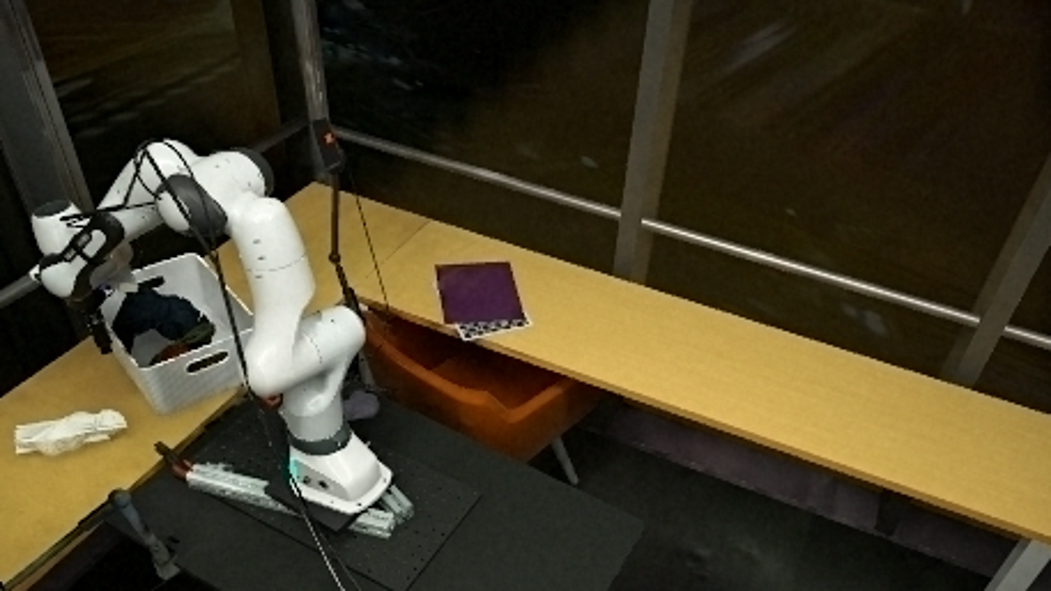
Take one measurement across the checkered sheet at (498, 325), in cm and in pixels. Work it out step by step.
True span ≈ 20.5 cm
Opposite edges: (460, 332), (531, 321)
Apparent span = √((531 - 460)² + (332 - 321)²) = 72 px
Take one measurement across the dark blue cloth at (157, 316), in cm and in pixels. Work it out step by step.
True span ≈ 13.0 cm
Opposite edges: (149, 287), (163, 337)
Apparent span = √((163 - 149)² + (337 - 287)²) = 52 px
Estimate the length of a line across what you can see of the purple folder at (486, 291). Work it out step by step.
True span ≈ 22.8 cm
Opposite edges: (439, 295), (517, 289)
Apparent span = √((517 - 439)² + (295 - 289)²) = 78 px
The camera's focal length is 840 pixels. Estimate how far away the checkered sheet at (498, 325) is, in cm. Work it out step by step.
Depth = focal length × true span / apparent span = 840 × 20.5 / 72 = 239.2 cm
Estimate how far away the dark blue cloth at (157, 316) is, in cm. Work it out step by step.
Depth = focal length × true span / apparent span = 840 × 13.0 / 52 = 210.0 cm
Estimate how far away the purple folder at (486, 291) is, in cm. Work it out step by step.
Depth = focal length × true span / apparent span = 840 × 22.8 / 78 = 245.5 cm
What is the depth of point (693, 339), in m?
2.418
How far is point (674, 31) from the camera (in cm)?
219.8
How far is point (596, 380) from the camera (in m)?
2.255
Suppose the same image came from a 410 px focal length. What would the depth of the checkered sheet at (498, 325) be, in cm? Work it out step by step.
Depth = focal length × true span / apparent span = 410 × 20.5 / 72 = 116.7 cm
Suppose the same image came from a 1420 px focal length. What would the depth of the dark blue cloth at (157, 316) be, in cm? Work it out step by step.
Depth = focal length × true span / apparent span = 1420 × 13.0 / 52 = 355.0 cm
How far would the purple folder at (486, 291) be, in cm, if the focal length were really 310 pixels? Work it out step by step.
Depth = focal length × true span / apparent span = 310 × 22.8 / 78 = 90.6 cm
